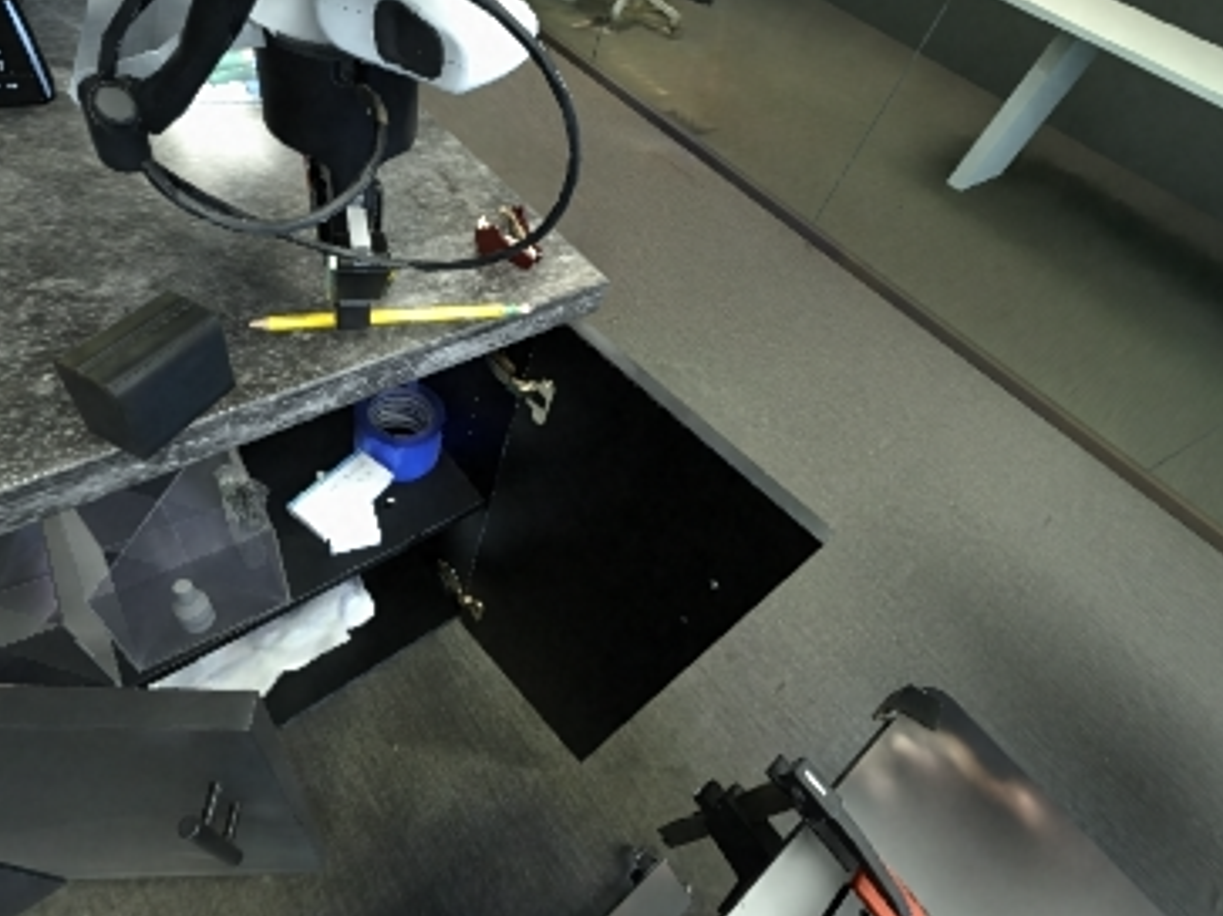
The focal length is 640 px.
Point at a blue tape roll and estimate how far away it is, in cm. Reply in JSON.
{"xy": [399, 405], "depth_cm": 84.4}
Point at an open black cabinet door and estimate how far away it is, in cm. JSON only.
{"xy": [594, 607], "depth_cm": 75.6}
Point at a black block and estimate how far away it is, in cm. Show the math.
Location: (160, 358)
Edges: (119, 320), (186, 427)
Size in the image = √((186 − 119)² + (427 − 320)²) = 126 px
Physical size ≈ 6.6 cm
Depth = focal length × physical size / size in the image = 640 × 6.6 / 126 = 33.5 cm
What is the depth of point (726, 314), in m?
2.019
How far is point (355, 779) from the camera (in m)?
1.020
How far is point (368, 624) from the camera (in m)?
1.059
